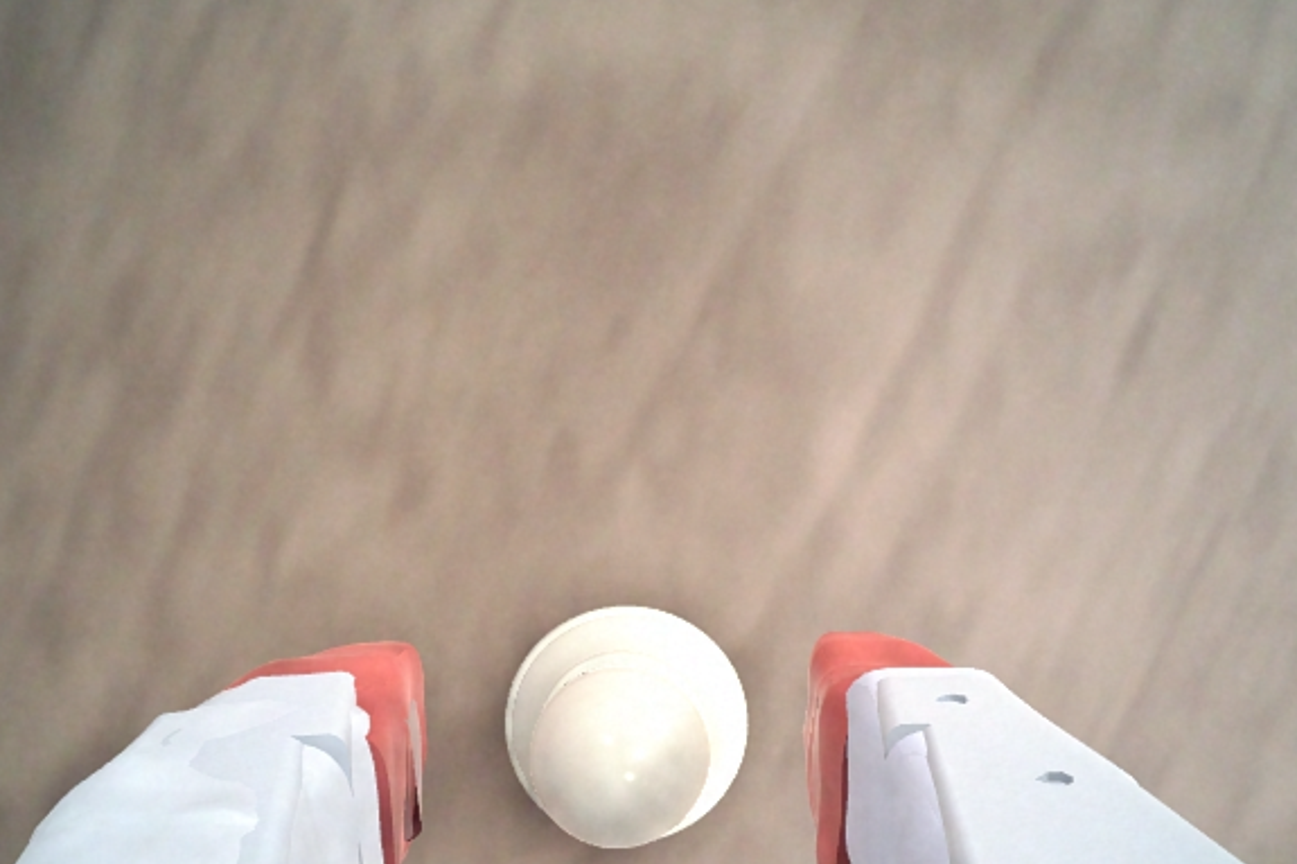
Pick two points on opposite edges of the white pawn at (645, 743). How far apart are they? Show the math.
Physical span ~ 1.9 cm
Edge pixels: (541, 639), (710, 808)
Apparent span = sqrt((710 - 541)**2 + (808 - 639)**2) = 239 px
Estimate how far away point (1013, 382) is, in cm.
14.0
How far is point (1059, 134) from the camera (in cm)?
14.0
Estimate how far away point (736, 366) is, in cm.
14.0
